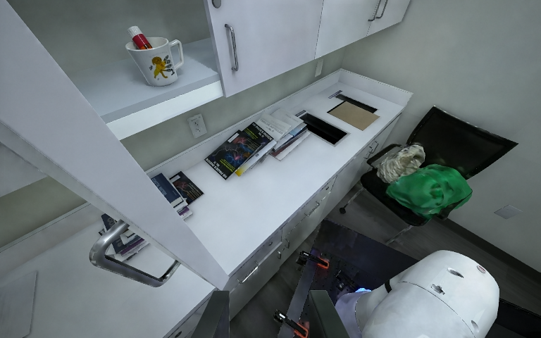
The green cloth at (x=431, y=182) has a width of 0.9 feet.
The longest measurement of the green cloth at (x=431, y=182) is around 1.3 feet.
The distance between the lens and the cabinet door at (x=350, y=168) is 4.0 feet.
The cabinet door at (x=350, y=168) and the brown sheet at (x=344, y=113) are 1.4 feet apart.
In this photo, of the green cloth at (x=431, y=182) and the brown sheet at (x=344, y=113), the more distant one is the brown sheet.
